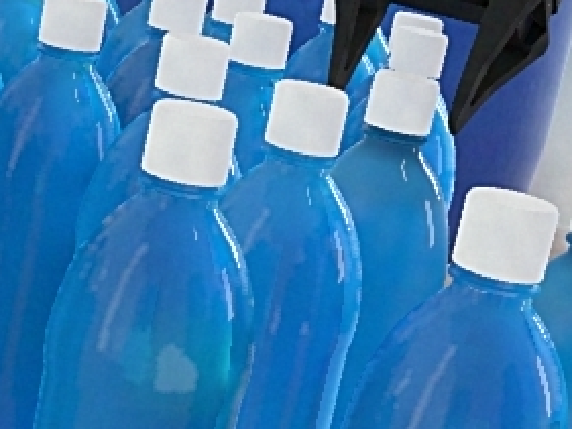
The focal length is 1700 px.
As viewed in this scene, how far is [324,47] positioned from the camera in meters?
1.145

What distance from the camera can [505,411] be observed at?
55.0cm

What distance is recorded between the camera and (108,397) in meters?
0.590

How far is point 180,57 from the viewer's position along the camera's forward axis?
75.4 centimetres

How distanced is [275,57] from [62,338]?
1.075 feet

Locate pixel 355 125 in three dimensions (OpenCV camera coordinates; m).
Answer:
(0.040, -0.052, 0.991)

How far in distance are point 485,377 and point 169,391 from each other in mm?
112

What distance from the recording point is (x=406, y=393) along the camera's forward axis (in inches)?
21.91

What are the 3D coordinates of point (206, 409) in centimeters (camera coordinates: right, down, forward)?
(-2.8, 6.9, 59.9)

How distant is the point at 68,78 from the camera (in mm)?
824

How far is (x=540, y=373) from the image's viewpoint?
1.834ft

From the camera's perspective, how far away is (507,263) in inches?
21.89

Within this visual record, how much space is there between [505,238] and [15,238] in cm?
33.6

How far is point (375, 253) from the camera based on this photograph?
782 mm

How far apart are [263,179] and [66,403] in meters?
0.139

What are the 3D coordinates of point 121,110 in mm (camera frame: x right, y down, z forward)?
(-92, -58, 950)

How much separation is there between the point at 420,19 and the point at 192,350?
0.515m

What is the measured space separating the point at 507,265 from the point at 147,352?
12.7cm
